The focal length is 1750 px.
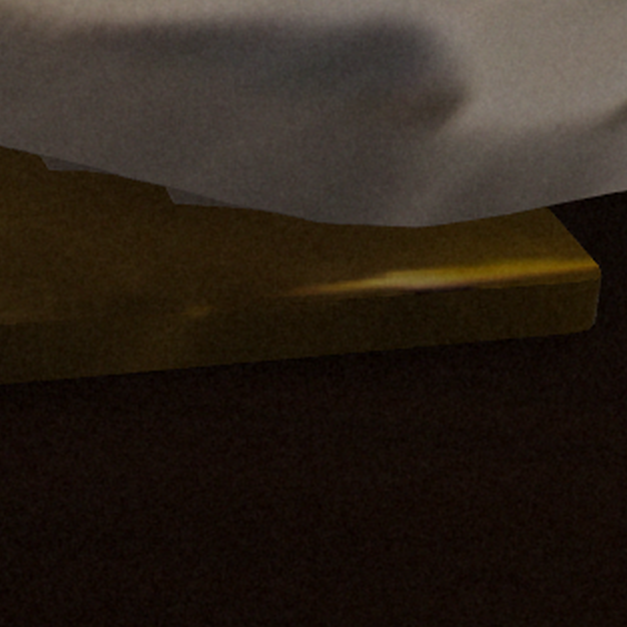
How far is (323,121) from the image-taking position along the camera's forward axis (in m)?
0.242

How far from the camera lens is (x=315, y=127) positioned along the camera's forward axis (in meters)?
0.243

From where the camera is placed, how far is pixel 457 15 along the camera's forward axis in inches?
9.42

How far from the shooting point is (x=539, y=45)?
9.65 inches

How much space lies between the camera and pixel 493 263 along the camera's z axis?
30.5 centimetres

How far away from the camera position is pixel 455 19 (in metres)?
0.239

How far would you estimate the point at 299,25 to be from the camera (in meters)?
0.235

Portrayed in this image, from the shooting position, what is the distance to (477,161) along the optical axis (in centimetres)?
25.4

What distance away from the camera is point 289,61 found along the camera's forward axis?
237mm
